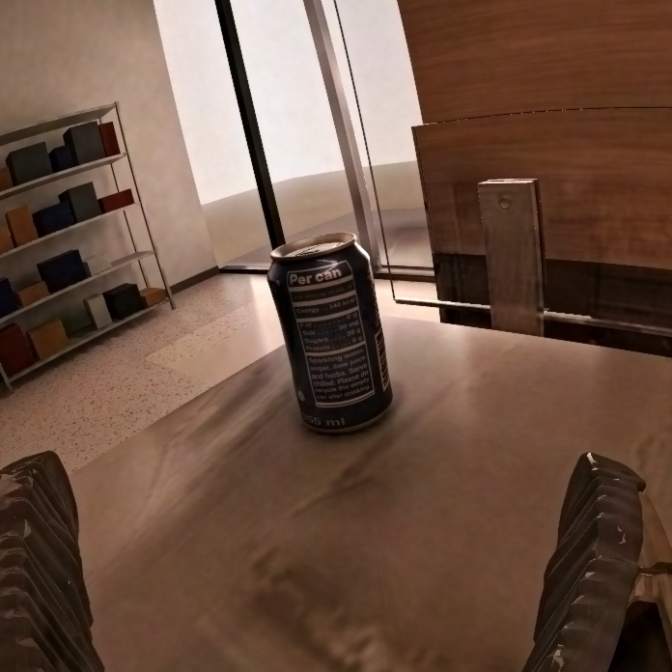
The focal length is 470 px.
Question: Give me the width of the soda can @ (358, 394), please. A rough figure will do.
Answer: around 6 cm

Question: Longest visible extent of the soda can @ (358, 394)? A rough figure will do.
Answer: around 13 cm

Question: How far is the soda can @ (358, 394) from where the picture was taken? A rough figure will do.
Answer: around 29 cm

